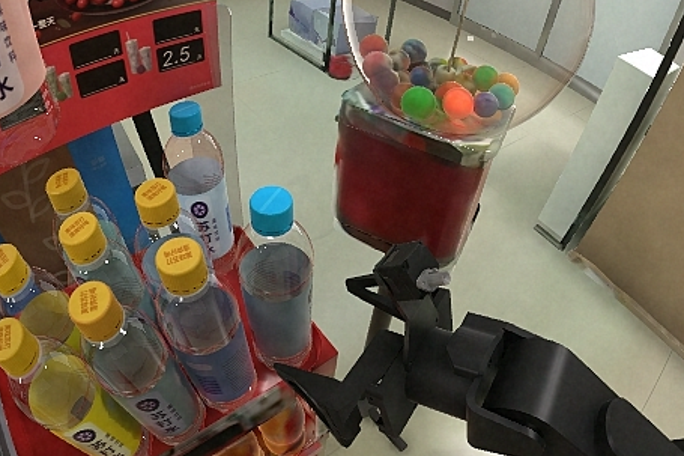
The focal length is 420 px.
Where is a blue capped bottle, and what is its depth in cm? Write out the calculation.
Position in the image: (278, 312)
Opposite edges: (242, 296), (312, 291)
Size in pixels = sqrt((312 - 242)^2 + (296 - 291)^2) = 70 px
Real size: about 5.6 cm
Distance = focal length * real size / size in pixels = 420 * 5.6 / 70 = 33.6 cm
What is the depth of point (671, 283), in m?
1.285
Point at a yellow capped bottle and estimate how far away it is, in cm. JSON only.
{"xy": [197, 330], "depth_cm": 24.2}
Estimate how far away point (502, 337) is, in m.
0.271
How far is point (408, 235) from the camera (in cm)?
49.4
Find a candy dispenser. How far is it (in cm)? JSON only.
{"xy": [481, 20], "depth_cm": 26.7}
